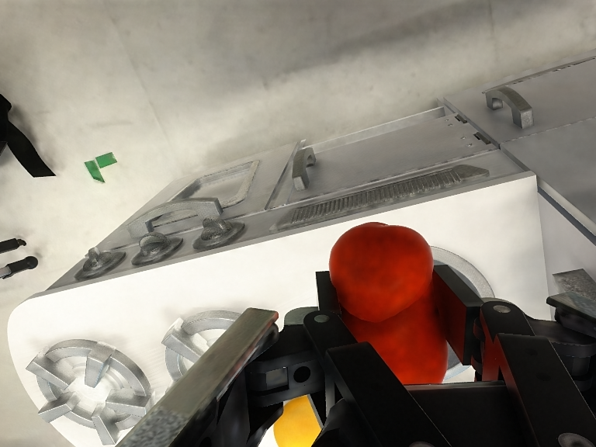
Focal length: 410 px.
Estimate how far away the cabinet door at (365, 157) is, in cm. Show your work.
Physical span ≈ 21.8 cm
Edge pixels: (291, 177), (475, 129)
Span in pixels = √((475 − 291)² + (177 − 129)²) = 190 px
Distance = focal length × physical span / span in pixels = 410 × 21.8 / 190 = 47.0 cm
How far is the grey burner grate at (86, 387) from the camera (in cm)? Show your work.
Physical span ≈ 13.5 cm
Edge pixels: (45, 346), (127, 429)
Span in pixels = √((127 − 45)² + (429 − 346)²) = 117 px
Distance = focal length × physical span / span in pixels = 410 × 13.5 / 117 = 47.3 cm
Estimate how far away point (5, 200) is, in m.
0.923
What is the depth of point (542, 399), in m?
0.079
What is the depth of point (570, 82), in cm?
50.5
